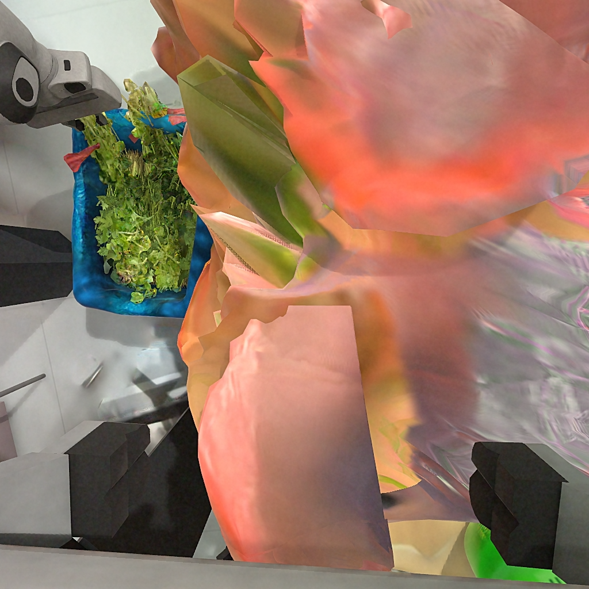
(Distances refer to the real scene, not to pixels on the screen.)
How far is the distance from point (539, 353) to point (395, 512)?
0.303 feet

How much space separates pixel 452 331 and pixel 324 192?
7.3 centimetres

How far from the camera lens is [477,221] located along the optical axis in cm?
12.3

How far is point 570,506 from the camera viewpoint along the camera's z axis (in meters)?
0.065

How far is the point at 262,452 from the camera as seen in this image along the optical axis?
11.5 cm

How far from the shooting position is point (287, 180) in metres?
0.151

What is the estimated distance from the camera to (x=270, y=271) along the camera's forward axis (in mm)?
160

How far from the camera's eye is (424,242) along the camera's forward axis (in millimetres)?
151

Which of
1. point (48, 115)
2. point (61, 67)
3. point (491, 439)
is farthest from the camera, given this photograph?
point (48, 115)

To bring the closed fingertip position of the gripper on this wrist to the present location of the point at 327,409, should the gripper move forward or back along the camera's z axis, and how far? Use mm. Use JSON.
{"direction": "forward", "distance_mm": 42}

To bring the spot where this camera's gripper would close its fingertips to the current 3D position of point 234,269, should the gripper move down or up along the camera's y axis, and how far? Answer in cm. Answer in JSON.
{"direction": "up", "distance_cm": 5.1}

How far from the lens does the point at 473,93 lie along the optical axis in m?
0.117

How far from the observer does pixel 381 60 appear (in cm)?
11.0

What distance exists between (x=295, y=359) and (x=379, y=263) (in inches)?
2.19

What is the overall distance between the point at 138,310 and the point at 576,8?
880 mm

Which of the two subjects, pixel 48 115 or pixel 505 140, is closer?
pixel 505 140

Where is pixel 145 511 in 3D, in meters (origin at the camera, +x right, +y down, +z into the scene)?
(-0.217, 0.316, 0.522)

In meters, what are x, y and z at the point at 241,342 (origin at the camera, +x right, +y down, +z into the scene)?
(-0.019, 0.018, 0.131)

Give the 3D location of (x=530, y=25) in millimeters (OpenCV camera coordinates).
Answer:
(75, -85, 114)

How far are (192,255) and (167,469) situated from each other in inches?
17.53

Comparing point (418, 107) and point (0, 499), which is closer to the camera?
point (0, 499)

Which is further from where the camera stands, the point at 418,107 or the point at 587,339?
the point at 587,339

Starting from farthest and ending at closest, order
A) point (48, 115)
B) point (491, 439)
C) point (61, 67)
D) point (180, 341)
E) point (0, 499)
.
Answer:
point (48, 115)
point (61, 67)
point (180, 341)
point (491, 439)
point (0, 499)

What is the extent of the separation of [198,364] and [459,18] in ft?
0.509

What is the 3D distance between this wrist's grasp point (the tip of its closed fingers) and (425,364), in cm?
8.1

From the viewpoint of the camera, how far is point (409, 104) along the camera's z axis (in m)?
0.115

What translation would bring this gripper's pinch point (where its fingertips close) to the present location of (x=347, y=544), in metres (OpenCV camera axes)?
(0.014, 0.041, 0.027)
